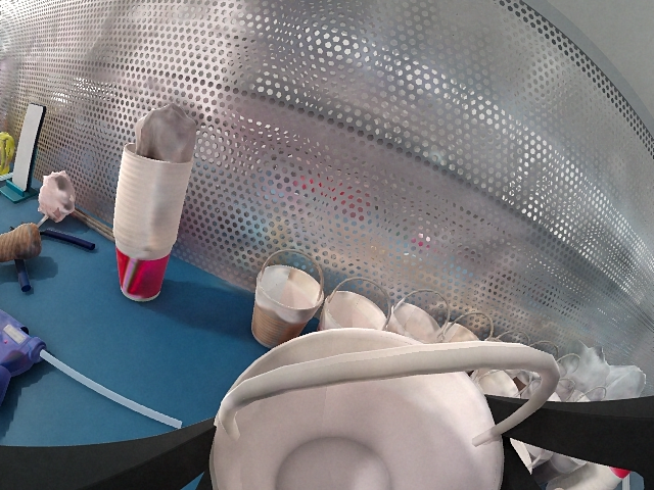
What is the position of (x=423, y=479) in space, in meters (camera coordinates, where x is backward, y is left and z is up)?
(-0.074, -0.035, -0.086)

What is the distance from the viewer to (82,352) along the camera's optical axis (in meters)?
0.185

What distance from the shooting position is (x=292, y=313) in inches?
10.54

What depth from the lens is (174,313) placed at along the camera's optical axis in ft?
0.938

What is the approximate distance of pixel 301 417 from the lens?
0.099 m

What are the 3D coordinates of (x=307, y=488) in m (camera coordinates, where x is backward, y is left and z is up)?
(-0.092, 0.009, -0.107)

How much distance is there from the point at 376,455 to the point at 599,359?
1.633 feet

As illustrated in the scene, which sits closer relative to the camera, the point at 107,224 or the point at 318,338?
the point at 318,338

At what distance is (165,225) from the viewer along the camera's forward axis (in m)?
0.245

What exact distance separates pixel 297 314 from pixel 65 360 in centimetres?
24.2

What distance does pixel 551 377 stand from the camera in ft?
0.097

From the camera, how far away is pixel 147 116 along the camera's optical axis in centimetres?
20.5

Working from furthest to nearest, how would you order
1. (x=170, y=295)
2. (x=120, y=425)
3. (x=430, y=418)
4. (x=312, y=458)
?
(x=170, y=295)
(x=120, y=425)
(x=312, y=458)
(x=430, y=418)

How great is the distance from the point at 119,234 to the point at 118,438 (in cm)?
19.0

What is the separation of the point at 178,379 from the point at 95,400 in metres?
0.086

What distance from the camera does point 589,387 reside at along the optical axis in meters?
0.296

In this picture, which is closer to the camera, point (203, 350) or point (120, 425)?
point (120, 425)

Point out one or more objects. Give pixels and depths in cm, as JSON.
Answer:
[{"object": "small bucket", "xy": [302, 296], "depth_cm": 33.2}, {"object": "twine spool", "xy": [11, 243], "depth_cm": 18.1}, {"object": "glue stick", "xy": [169, 421], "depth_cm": 17.5}, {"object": "teal phone stand", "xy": [15, 193], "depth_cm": 28.0}]
